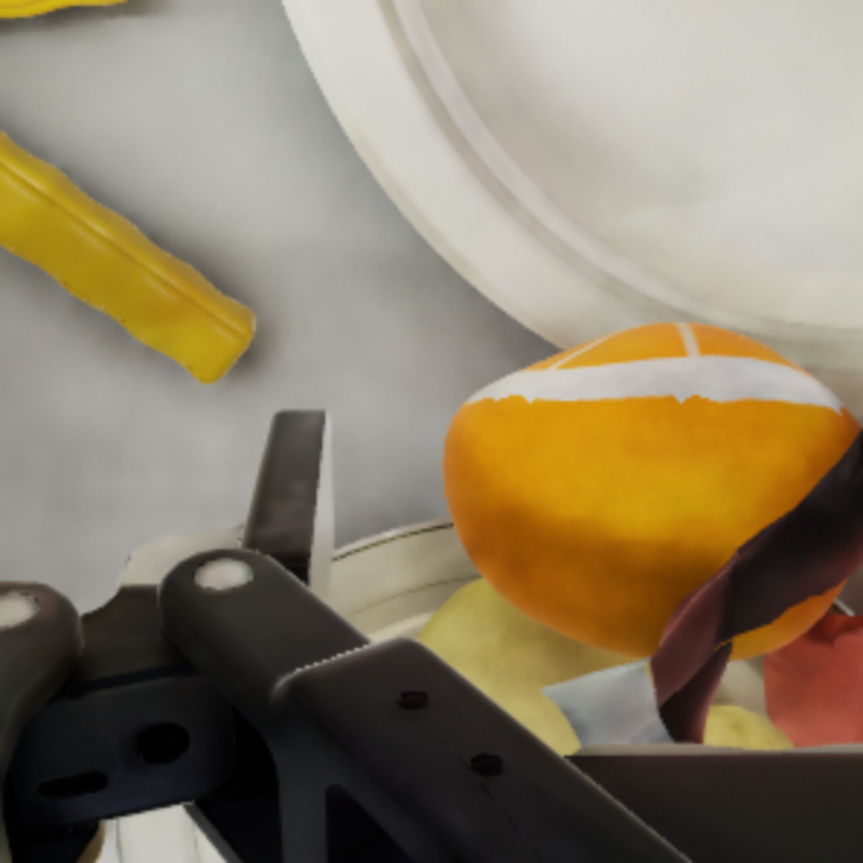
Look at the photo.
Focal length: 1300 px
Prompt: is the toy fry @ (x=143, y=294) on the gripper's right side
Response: nope

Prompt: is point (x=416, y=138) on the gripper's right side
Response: nope

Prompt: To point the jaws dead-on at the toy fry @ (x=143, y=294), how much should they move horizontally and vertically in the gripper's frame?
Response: 6.8 centimetres to the left, then 1.1 centimetres up

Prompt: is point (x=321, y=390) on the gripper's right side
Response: nope

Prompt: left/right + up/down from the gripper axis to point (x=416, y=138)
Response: 2.7 centimetres to the left, then 3.7 centimetres up

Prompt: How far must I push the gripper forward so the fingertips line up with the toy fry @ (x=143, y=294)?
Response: 3.1 centimetres

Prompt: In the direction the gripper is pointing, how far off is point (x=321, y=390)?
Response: 4.3 centimetres

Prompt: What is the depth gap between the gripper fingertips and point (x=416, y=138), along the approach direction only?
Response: 1.9 centimetres

